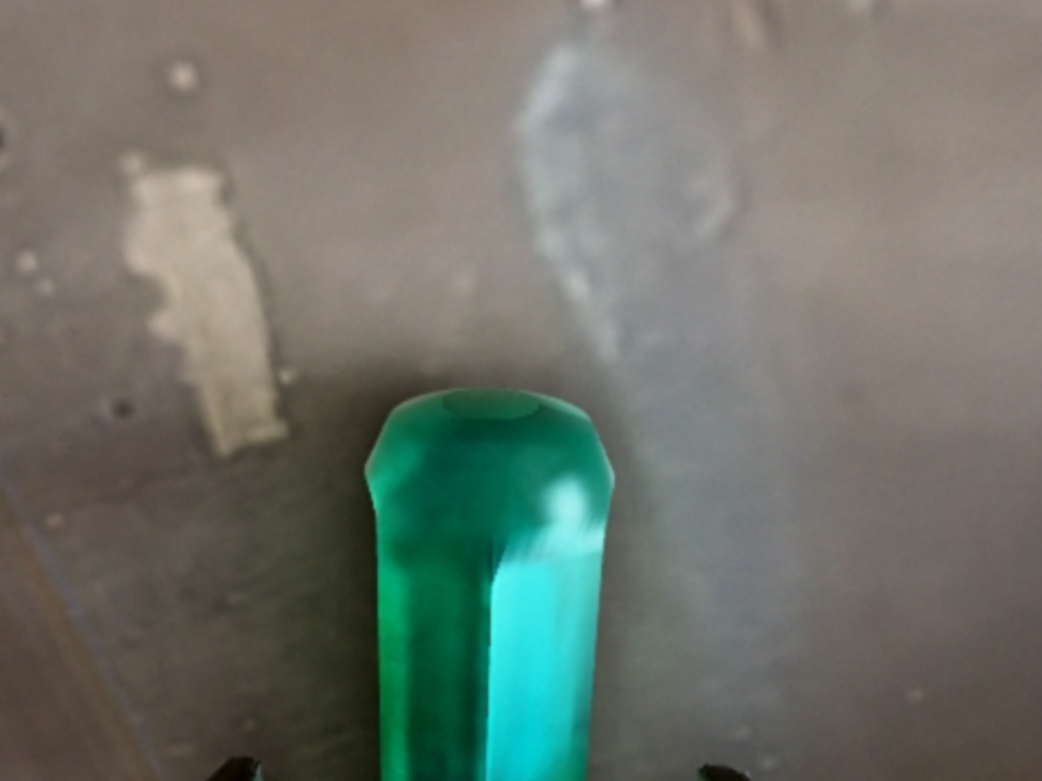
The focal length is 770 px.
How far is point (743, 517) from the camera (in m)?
0.097
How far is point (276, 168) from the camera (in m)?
0.090
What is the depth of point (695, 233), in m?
0.090
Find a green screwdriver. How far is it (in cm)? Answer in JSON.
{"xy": [509, 532], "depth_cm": 6.9}
